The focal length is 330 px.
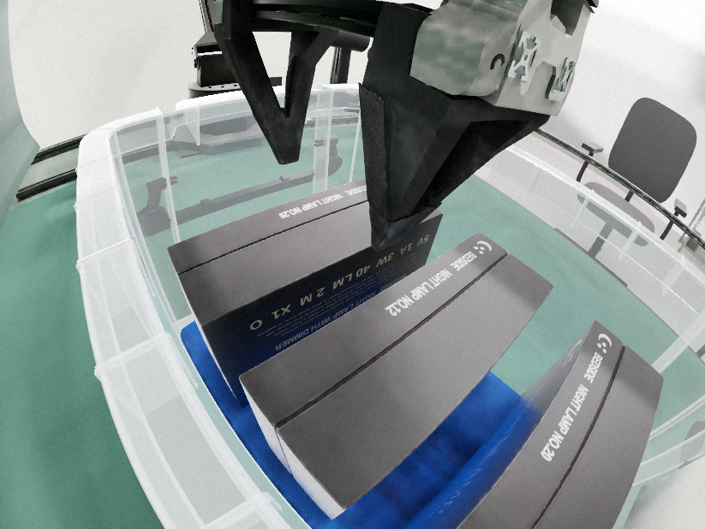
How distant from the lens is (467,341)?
0.11 m

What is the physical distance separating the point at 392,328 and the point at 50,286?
0.34 metres

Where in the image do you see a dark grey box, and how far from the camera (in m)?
(354, 424), 0.088 m

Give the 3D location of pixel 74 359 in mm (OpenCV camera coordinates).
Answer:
(-224, 75, 187)

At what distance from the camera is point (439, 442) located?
0.549 ft

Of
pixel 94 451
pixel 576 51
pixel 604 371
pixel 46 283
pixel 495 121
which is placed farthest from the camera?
pixel 46 283

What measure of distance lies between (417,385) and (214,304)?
0.08 m

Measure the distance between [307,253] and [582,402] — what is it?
133mm

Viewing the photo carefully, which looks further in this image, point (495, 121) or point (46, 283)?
point (46, 283)

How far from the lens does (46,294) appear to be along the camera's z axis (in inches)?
8.70

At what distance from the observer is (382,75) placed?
0.196ft

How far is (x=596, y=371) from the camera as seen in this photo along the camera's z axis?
10.7 centimetres

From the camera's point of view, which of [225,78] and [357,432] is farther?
[225,78]

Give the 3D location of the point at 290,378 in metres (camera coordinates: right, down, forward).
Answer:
(-0.020, 0.036, 0.097)

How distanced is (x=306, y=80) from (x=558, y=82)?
0.12 m

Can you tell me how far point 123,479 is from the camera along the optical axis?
0.14 meters

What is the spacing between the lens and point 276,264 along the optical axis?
138 millimetres

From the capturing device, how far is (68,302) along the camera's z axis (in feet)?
0.73
